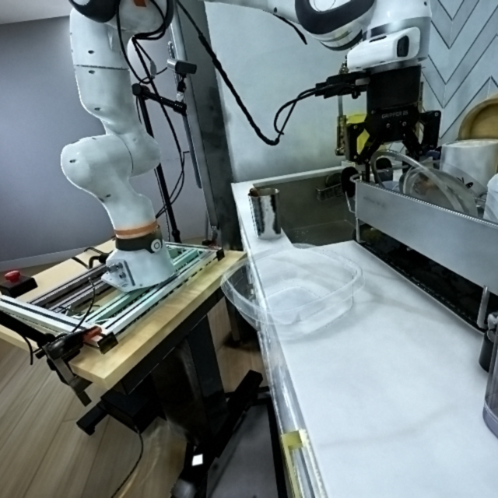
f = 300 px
Roughly how far is the clear plastic container at <301, 275> from the dish rack at <454, 261> in the actual scene? Report lengths in cm. Answer: They're about 21.6 cm apart.
Width of the clear plastic container at <301, 275> greater than 7 cm? Answer: Yes.
Which object lies further away from the lens, the clear plastic container at <301, 275> or the steel cup? Answer: The steel cup is further.
